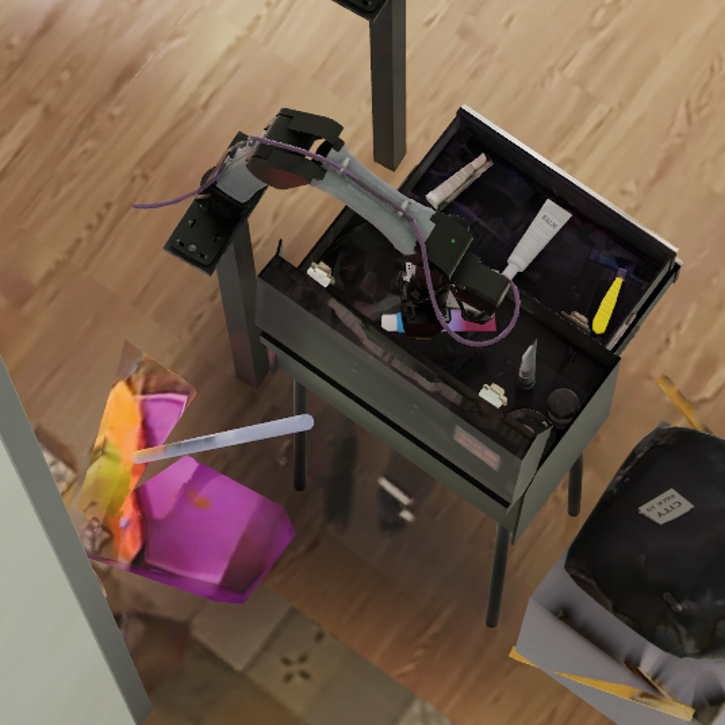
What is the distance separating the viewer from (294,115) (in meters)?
4.155

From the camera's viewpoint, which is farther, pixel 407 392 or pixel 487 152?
pixel 487 152

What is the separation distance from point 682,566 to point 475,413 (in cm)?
60.5

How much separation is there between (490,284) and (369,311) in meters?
0.316

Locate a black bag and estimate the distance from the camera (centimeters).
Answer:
[659,560], 464.8 centimeters

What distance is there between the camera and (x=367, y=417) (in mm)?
4622

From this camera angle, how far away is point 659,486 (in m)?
4.727

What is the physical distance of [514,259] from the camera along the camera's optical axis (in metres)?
4.564

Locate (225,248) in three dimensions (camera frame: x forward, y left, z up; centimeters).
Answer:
(452.2, 19.8, 16.5)

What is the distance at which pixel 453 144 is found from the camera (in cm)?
464.5

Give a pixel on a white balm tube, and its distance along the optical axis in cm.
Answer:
(539,233), 458.6 cm

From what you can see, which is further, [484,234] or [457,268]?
[484,234]

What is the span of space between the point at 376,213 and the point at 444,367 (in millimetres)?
401

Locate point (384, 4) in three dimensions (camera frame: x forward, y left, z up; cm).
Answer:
(463.7, -3.3, 53.0)

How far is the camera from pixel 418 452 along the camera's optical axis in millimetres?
4450

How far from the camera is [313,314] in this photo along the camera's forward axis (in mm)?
4239

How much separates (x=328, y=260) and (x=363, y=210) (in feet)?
1.243

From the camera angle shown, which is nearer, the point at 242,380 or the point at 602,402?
the point at 602,402

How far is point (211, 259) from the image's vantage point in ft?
14.786
